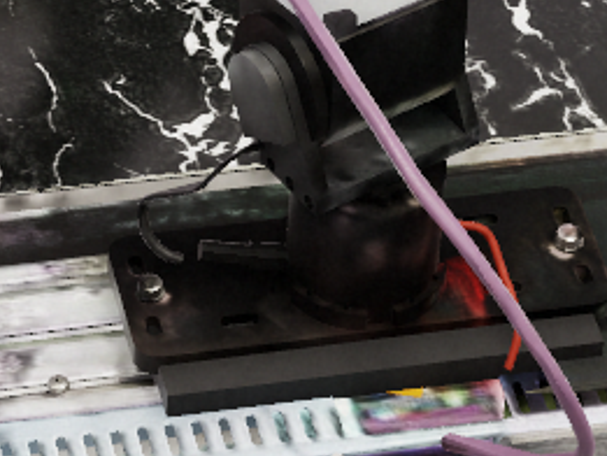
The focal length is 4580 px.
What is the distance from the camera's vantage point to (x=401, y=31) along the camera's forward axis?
1781mm

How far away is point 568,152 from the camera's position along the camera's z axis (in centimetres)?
198.1

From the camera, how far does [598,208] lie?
1.936 m

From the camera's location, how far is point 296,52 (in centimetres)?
177.6

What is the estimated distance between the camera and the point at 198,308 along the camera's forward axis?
1855mm

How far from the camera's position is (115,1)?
6.636 ft

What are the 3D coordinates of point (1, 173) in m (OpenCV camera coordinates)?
(-0.128, -0.023, 1.938)

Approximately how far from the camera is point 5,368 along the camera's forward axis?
1.851 meters

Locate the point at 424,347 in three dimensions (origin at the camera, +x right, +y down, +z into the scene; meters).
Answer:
(0.049, 0.048, 1.853)

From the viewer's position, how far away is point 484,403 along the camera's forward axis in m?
1.851

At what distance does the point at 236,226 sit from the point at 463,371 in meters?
0.115

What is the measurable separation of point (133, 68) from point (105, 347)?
174 mm

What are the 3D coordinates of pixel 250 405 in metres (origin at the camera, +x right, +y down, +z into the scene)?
(-0.021, 0.071, 1.840)

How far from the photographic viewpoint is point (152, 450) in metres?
1.821
